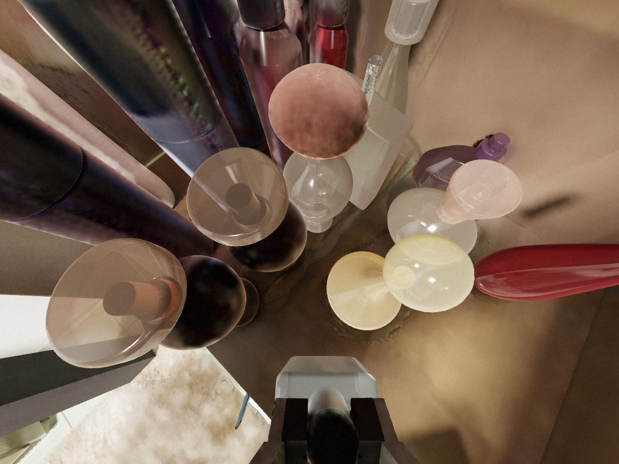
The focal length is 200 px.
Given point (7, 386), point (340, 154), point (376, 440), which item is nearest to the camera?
point (376, 440)

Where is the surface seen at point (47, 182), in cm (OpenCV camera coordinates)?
(-11.2, -2.1, 8.9)

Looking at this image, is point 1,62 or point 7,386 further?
point 7,386

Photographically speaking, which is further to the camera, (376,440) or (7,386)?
(7,386)

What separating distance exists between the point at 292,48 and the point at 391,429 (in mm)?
215

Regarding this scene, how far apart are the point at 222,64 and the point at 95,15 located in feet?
0.44

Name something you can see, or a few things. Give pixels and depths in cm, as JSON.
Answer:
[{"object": "glossy red tapered container", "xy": [516, 277], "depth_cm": 15.8}]

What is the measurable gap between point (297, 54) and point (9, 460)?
1621mm

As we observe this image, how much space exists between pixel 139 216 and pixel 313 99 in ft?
0.42

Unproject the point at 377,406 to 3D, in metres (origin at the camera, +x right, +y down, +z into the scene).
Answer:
(0.029, 0.075, 0.085)

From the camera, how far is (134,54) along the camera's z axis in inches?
3.32

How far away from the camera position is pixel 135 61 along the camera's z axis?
0.284 ft

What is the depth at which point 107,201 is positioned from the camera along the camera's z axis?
0.11 metres

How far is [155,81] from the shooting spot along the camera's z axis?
94 millimetres

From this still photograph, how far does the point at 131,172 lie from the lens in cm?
19.0

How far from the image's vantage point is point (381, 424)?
0.08 meters

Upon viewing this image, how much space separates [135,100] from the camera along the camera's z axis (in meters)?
0.10

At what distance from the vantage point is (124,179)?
12.8cm
